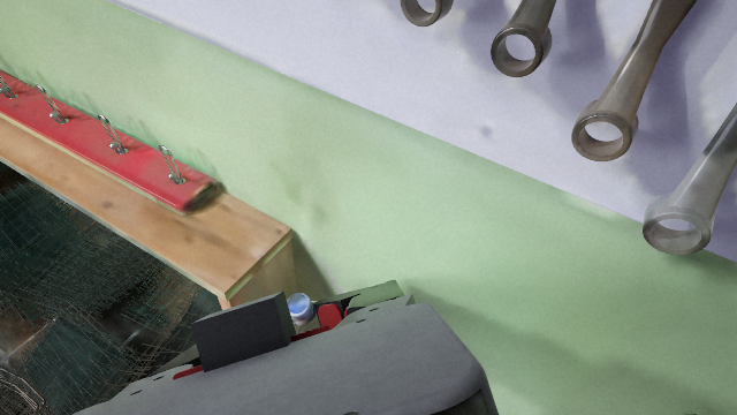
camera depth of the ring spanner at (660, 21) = 0.14 m
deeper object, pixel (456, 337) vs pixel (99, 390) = Pixel (99, 390)
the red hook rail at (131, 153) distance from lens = 0.42 m
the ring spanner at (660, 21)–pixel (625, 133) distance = 0.04 m
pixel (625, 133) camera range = 0.14 m
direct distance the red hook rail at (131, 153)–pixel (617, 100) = 0.42 m
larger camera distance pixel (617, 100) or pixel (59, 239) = Pixel (59, 239)
